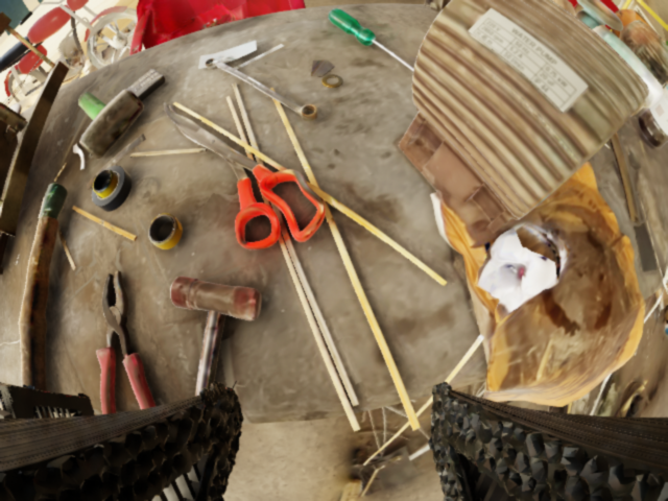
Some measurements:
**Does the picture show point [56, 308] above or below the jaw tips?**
Above

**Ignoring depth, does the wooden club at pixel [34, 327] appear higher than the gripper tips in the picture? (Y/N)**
Y

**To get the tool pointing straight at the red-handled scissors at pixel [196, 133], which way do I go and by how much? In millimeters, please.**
Left: 167 mm / up: 160 mm

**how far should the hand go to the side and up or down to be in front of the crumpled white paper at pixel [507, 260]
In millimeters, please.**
Right: 153 mm / up: 19 mm

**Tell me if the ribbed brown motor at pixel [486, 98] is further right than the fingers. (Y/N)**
Y

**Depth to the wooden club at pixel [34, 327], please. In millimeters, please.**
Around 218 mm

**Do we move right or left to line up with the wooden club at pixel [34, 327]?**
Left

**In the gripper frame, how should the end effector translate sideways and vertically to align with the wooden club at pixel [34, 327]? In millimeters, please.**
Left: 352 mm / down: 60 mm

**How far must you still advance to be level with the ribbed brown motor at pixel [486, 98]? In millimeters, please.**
Around 117 mm

